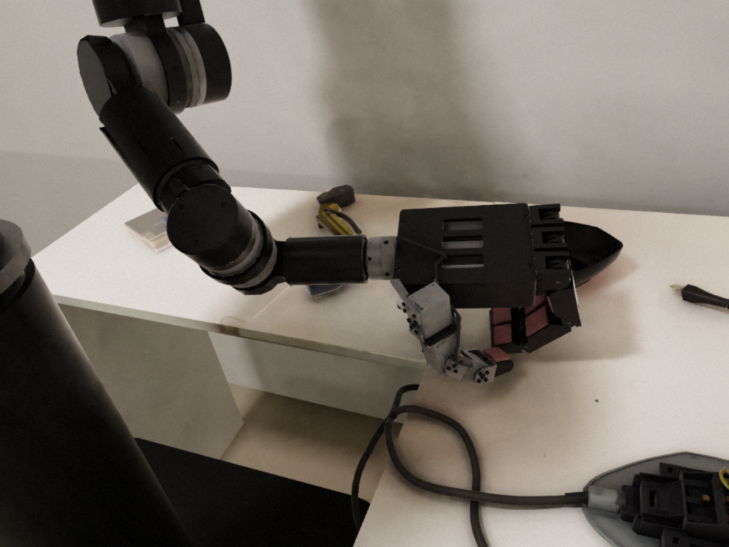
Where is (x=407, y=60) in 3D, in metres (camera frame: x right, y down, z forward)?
(0.071, -0.353, 0.941)

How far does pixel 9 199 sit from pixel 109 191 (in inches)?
16.86

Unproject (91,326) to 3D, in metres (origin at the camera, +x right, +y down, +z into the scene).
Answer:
(-0.519, 0.101, 1.082)

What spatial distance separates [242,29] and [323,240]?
2.069 feet

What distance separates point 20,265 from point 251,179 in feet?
2.657

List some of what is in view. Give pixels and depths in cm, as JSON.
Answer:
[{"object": "black power cord", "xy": [557, 500], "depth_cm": 47.2}]

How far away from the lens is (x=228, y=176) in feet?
4.104

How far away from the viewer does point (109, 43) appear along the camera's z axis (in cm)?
63.9

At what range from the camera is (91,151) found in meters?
1.379

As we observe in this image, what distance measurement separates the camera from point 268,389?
1682 mm

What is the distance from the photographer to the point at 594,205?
0.959 metres

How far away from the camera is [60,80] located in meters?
1.282

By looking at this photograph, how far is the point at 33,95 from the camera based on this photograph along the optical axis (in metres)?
1.346

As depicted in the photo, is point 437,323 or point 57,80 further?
point 57,80

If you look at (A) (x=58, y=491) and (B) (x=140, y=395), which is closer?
(A) (x=58, y=491)

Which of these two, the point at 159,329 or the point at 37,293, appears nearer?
the point at 37,293

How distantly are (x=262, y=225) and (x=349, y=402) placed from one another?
3.530 feet

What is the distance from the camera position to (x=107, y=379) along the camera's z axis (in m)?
1.132
